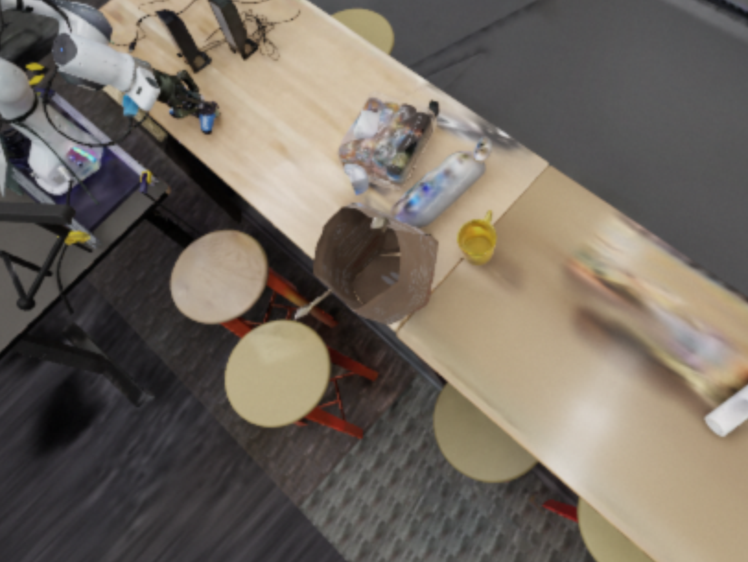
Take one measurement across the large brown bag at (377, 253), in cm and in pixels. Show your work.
Actual span ~ 18.2 cm
Endpoints: (360, 314), (389, 215)
Apparent span = sqrt((389 - 360)**2 + (314 - 215)**2) = 103 px
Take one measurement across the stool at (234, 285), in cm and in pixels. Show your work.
Actual span ~ 30.0 cm
Endpoints: (195, 320), (266, 258)
Apparent span = sqrt((266 - 195)**2 + (320 - 258)**2) = 94 px
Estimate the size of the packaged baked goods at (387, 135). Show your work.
Actual span ~ 27.6 cm
Endpoints: (356, 195), (406, 101)
Apparent span = sqrt((406 - 356)**2 + (195 - 101)**2) = 106 px
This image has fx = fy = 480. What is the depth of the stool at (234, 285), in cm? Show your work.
Depth = focal length * actual span / apparent span = 480 * 30.0 / 94 = 153.2 cm
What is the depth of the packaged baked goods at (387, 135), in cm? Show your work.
Depth = focal length * actual span / apparent span = 480 * 27.6 / 106 = 125.0 cm
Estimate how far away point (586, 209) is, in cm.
121.9
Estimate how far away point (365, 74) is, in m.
1.417
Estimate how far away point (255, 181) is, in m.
1.341
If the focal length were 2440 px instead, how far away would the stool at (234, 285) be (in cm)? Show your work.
Depth = focal length * actual span / apparent span = 2440 * 30.0 / 94 = 778.7 cm
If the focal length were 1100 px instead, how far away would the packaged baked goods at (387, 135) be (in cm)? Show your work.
Depth = focal length * actual span / apparent span = 1100 * 27.6 / 106 = 286.4 cm
